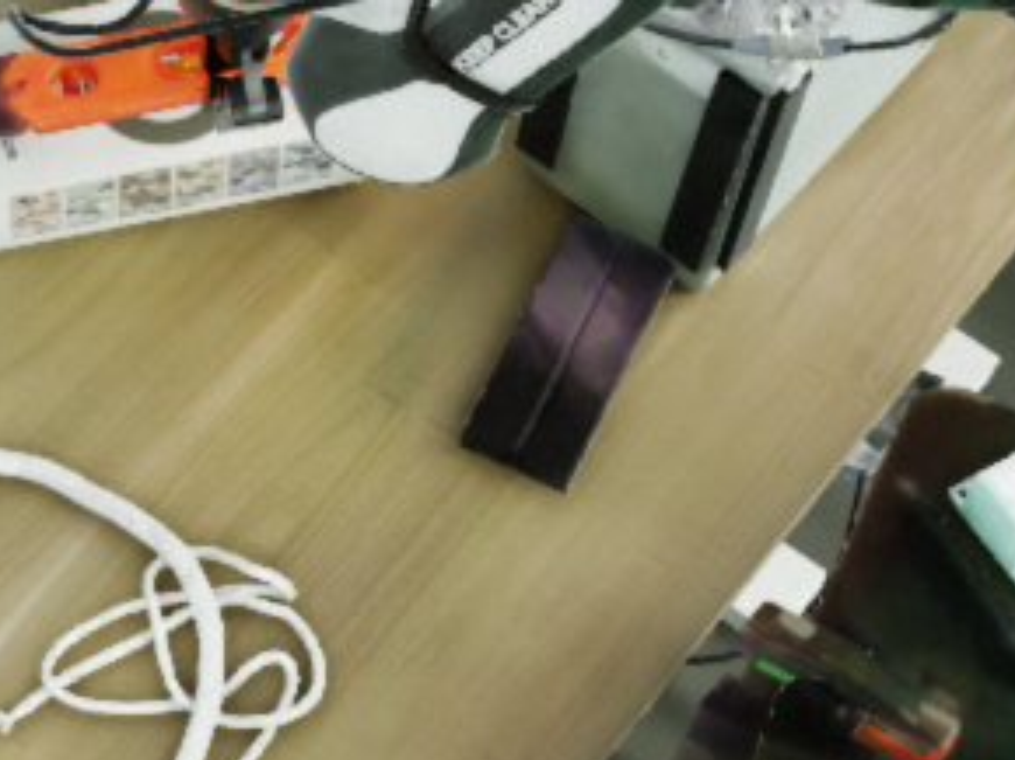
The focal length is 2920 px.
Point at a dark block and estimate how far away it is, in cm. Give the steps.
Position in the image: (610, 274)
Edges: (515, 326), (622, 379)
Size in pixels = √((622 - 515)² + (379 - 326)²) = 119 px
True size ≈ 6.6 cm
Depth = focal length · true size / size in pixels = 2920 · 6.6 / 119 = 161.9 cm
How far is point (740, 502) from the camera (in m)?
1.585
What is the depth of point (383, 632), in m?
1.552
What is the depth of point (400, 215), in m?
1.654
